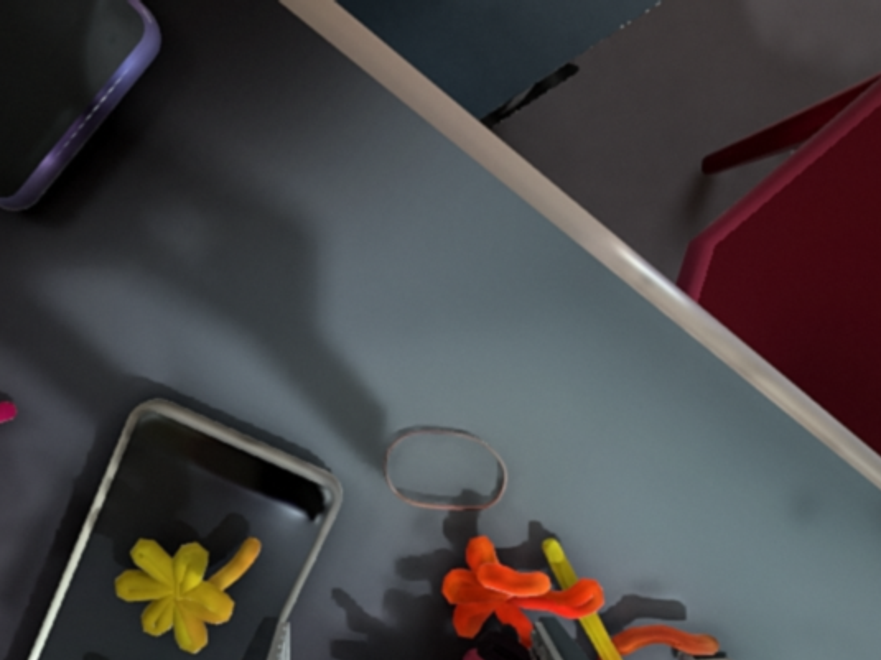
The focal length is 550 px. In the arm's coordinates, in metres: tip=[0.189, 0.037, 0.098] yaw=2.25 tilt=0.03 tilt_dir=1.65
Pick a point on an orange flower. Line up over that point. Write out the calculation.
Orange flower: at (531, 591)
Going straight down, the gripper lands at: (394, 564)
Offset right in the image ~ 0.045 m
Offset up in the image ~ 0.002 m
Image right, in the arm's axes = (cos(yaw), sin(yaw)) = (cos(2.25), sin(2.25)) = (-0.628, 0.778)
Image up, in the arm's axes = (-sin(yaw), cos(yaw)) = (-0.778, -0.628)
Move = offset right * image right + offset up * image up = 0.045 * (-0.628, 0.778) + 0.002 * (-0.778, -0.628) = (-0.030, 0.034) m
Target = tip + move = (0.189, 0.037) + (-0.030, 0.034) = (0.159, 0.071) m
Length of the move = sqrt((-0.030)**2 + 0.034**2) = 0.045 m
Lined up before the move (within 0.02 m)? 0.045 >= 0.02, so no
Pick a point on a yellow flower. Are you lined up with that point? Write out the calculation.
Yellow flower: at (209, 601)
Going straight down, the gripper lands at: (394, 564)
Offset right in the image ~ -0.064 m
Offset up in the image ~ 0.004 m
Image right, in the arm's axes = (cos(yaw), sin(yaw)) = (cos(2.25), sin(2.25)) = (-0.628, 0.778)
Image up, in the arm's axes = (-sin(yaw), cos(yaw)) = (-0.778, -0.628)
Move = offset right * image right + offset up * image up = -0.064 * (-0.628, 0.778) + 0.004 * (-0.778, -0.628) = (0.037, -0.052) m
Target = tip + move = (0.189, 0.037) + (0.037, -0.052) = (0.226, -0.015) m
Length of the move = sqrt(0.037**2 + (-0.052)**2) = 0.064 m
Lined up (within 0.02 m)? 0.064 >= 0.02, so no
